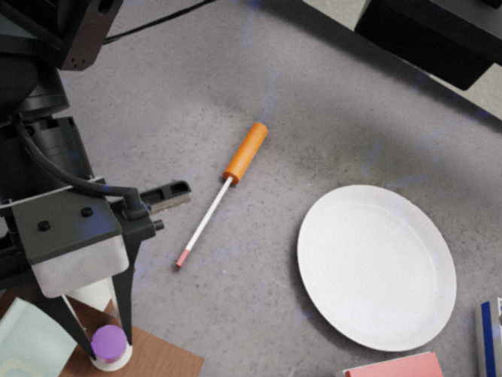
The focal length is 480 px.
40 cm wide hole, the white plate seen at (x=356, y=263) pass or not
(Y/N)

Y

